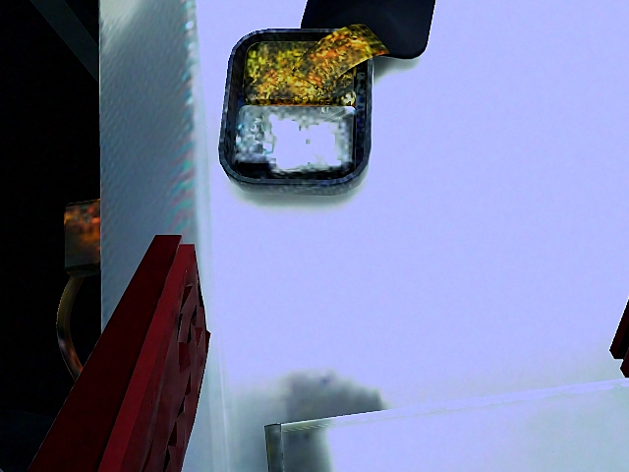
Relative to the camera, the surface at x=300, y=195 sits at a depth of 15.2 centimeters.
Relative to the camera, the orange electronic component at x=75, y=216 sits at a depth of 26.0 centimeters.
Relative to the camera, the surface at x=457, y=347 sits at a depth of 13.7 centimeters.
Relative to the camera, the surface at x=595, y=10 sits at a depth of 16.2 centimeters.
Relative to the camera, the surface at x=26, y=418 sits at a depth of 75.2 centimeters.
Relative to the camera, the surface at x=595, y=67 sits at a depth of 15.6 centimeters.
